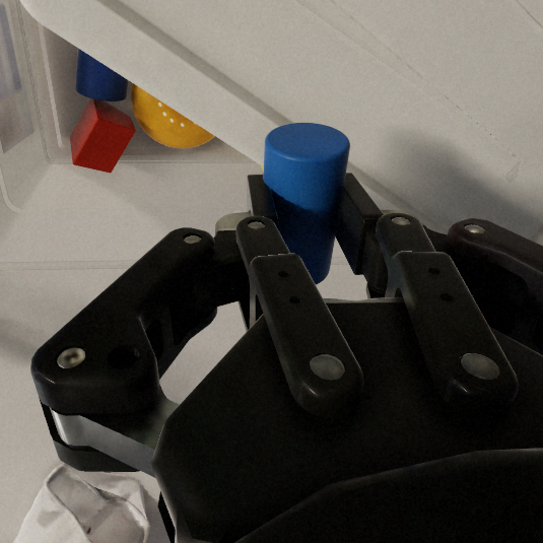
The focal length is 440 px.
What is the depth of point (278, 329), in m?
0.08
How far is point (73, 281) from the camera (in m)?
0.41
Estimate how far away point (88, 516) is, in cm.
60.9
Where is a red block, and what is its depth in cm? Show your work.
Location: (107, 133)
Endpoints: (82, 167), (116, 108)
Apparent size = sqrt((116 - 82)**2 + (167 - 108)**2) = 68 px
Actual size ~ 5.1 cm
Distance from the camera = focal length * actual size / apparent size = 440 * 5.1 / 68 = 33.0 cm
